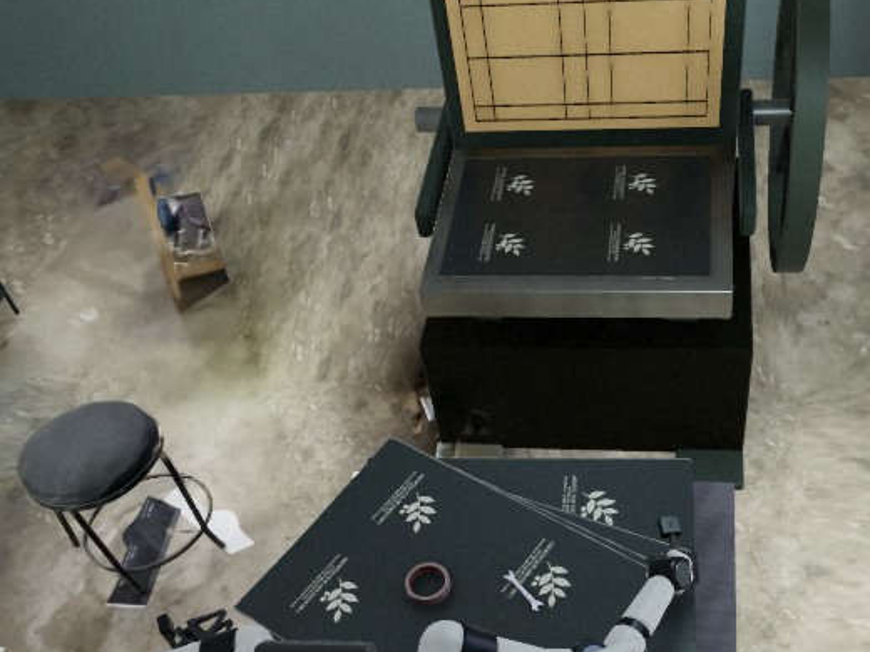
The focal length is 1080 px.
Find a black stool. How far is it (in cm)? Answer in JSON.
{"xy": [81, 452], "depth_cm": 316.2}
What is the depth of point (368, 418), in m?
3.847
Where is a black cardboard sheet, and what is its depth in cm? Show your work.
Location: (668, 206)
Edge pixels: (453, 215), (711, 215)
Apparent size = 711 - 453 = 258 px
Actual size ≈ 74.7 cm
Depth = focal length * actual size / apparent size = 1080 * 74.7 / 258 = 312.7 cm
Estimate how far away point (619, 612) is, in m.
2.219
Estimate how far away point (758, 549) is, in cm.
333.5
